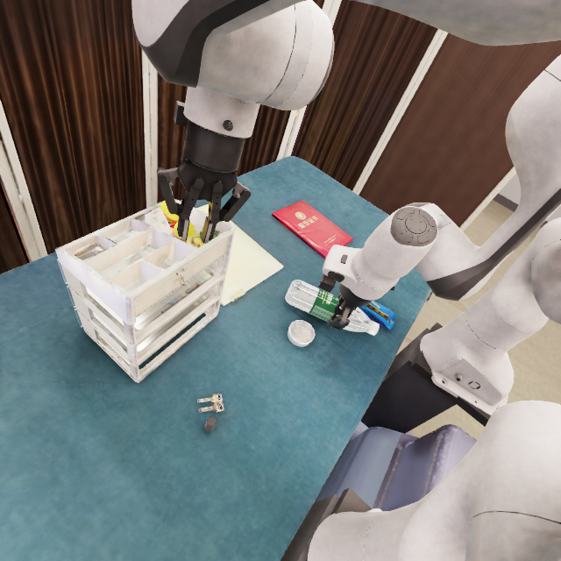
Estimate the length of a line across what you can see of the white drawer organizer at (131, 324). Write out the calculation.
Real span ≈ 26.3 cm
Edges: (112, 223), (202, 328)
Span in pixels = √((202 − 112)² + (328 − 223)²) = 138 px
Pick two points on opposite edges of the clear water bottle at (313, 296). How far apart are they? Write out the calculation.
Real span ≈ 6.0 cm
Edges: (306, 311), (317, 288)
Span in pixels = √((317 − 306)² + (311 − 288)²) = 25 px
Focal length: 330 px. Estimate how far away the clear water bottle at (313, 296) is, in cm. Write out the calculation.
Depth = focal length × real span / span in pixels = 330 × 6.0 / 25 = 79.2 cm
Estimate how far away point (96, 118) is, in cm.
92.5
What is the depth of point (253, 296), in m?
0.78
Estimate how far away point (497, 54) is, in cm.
116.3
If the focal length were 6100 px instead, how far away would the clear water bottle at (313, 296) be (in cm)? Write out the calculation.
Depth = focal length × real span / span in pixels = 6100 × 6.0 / 25 = 1464.0 cm
